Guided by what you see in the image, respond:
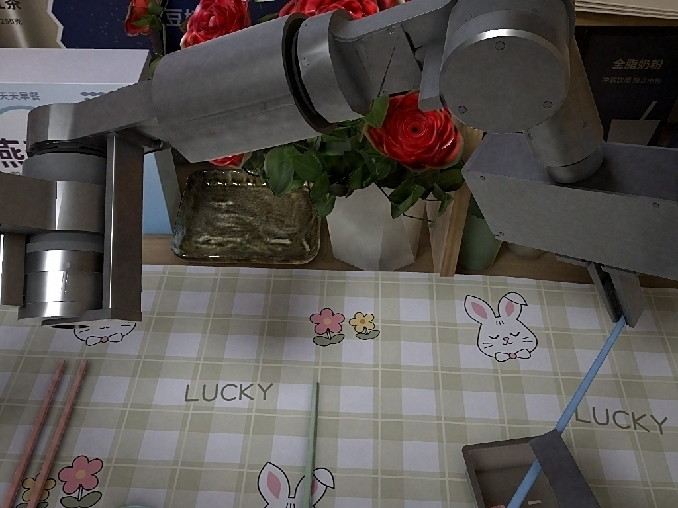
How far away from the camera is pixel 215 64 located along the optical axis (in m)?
0.391

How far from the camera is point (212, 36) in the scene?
612 mm

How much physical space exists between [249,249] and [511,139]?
0.465 m

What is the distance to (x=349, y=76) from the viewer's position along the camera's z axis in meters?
0.384

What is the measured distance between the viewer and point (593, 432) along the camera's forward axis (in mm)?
702

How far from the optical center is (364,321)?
0.796m

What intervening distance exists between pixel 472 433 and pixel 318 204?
0.925ft

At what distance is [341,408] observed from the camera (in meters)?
0.718

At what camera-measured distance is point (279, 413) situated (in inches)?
28.08

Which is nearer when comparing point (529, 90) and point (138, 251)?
point (529, 90)

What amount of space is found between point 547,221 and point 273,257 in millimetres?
431

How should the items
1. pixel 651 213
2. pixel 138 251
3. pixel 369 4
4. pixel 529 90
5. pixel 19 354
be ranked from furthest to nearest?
1. pixel 19 354
2. pixel 369 4
3. pixel 138 251
4. pixel 651 213
5. pixel 529 90

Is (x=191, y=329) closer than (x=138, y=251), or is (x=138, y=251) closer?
(x=138, y=251)

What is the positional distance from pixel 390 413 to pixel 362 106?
40.8 cm

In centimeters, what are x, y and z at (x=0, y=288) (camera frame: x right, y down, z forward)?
(-21.0, 2.1, 42.6)

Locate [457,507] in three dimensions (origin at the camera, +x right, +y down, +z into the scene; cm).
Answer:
(11.2, 23.9, 64.7)

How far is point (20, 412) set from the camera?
27.96 inches
